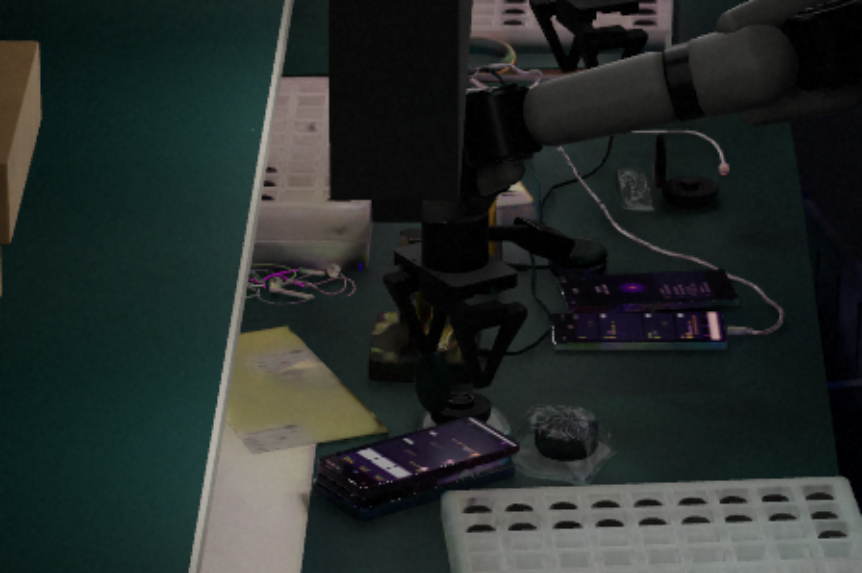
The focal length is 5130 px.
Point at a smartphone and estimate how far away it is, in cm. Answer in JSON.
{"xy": [582, 295], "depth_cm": 474.2}
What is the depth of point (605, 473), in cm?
441.1
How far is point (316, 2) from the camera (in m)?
5.504
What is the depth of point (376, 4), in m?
2.724
